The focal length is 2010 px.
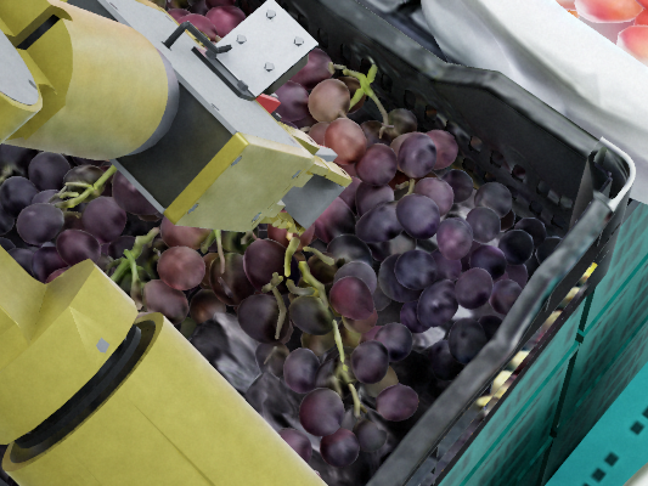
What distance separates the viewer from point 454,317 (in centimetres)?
124.1

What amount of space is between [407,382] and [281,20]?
1.519ft

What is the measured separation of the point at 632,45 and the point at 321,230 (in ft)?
0.725

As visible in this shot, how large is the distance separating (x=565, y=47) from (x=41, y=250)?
0.341 metres

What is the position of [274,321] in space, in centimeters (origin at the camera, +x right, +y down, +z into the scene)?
(-3.0, 4.7, 119.4)

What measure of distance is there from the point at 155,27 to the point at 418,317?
487 mm

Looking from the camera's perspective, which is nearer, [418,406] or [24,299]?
[24,299]

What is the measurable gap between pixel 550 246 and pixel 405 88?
0.133 metres

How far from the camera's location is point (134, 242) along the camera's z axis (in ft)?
4.017

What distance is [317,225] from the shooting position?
4.023 feet

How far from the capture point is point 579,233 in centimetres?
114.0

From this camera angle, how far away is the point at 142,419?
22.79 inches

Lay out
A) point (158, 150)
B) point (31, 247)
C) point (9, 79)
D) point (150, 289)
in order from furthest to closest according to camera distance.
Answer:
point (31, 247), point (150, 289), point (158, 150), point (9, 79)

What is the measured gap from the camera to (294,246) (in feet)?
3.907

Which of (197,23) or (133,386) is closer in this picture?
(133,386)

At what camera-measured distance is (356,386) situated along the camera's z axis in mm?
1204

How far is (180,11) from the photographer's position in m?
1.287

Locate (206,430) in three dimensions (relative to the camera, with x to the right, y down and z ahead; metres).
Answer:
(-0.034, 0.055, 0.589)

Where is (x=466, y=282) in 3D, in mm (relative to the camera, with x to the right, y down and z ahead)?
(84, 23, 1190)

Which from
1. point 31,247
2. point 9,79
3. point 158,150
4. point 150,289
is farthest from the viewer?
point 31,247

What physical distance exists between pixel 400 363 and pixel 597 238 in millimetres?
144

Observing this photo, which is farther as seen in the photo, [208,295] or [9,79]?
[208,295]

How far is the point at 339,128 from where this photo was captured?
1.209 m
